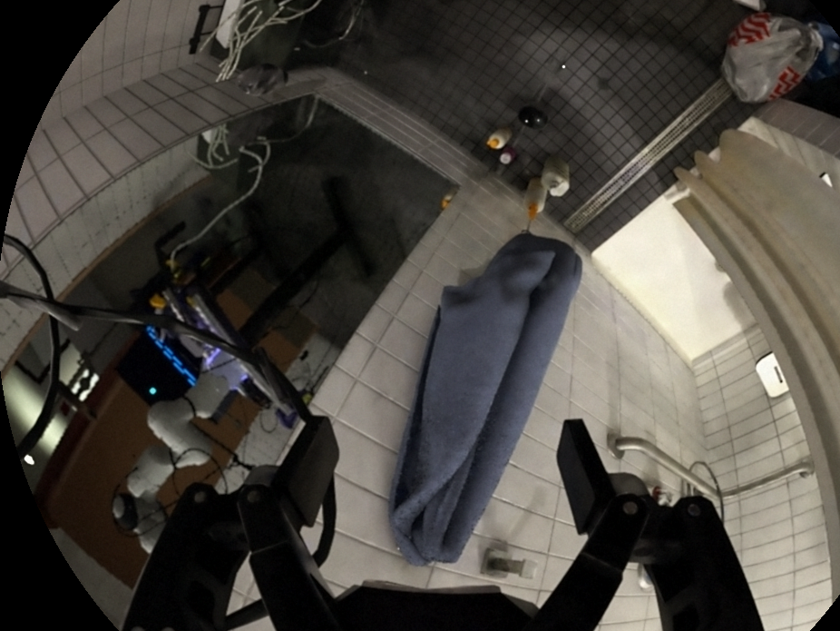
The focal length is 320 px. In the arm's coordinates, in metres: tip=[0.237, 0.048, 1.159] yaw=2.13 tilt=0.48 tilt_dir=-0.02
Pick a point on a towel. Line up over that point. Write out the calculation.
Towel: at (518, 321)
Where the gripper would land: (552, 103)
Error right in the picture ≈ 0.008 m (measured in the arm's xy plane; from this camera angle, the point appears left of the landing spot)
Error up in the picture ≈ -0.259 m
Picture right, in the arm's axes = (cos(yaw), sin(yaw)) = (cos(2.13), sin(2.13)) = (-0.531, 0.848)
Picture up, in the arm's axes = (-sin(yaw), cos(yaw)) = (-0.848, -0.531)
Move = error right · picture right + error up · picture up = 0.008 · (-0.531, 0.848) + (-0.259) · (-0.848, -0.531) = (0.215, 0.144) m
Goal = tip + move = (0.237, 0.048) + (0.215, 0.144) = (0.452, 0.192) m
Length of the move = √(0.215² + 0.144²) = 0.259 m
Lined up before the move (within 0.02 m)? 0.259 ≥ 0.02, so no
